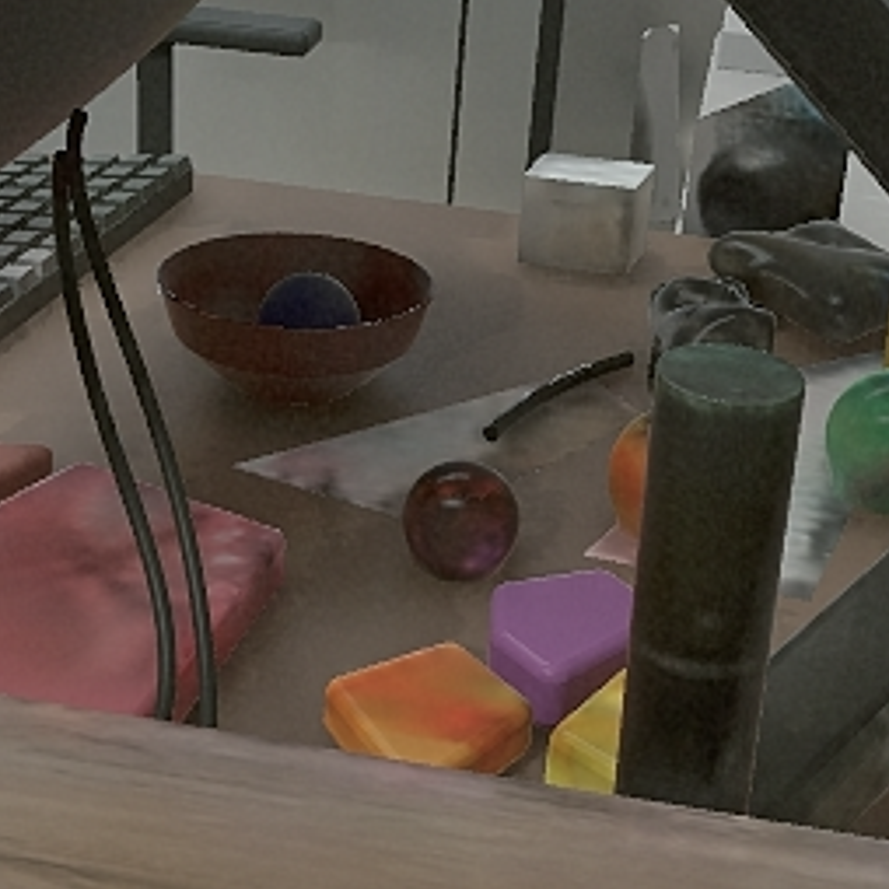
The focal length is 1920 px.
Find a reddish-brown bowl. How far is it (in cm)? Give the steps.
Pixel: (232, 292)
Edges: (165, 305), (419, 331)
Size in the image = sqrt((419 - 165)**2 + (331 - 305)**2) = 255 px
Physical size ~ 11.3 cm
Depth = focal length * physical size / size in the image = 1920 * 11.3 / 255 = 85.1 cm
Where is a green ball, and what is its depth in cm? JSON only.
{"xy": [873, 439], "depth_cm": 79.8}
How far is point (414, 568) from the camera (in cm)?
74.6
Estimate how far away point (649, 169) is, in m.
1.064
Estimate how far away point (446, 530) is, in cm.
72.3
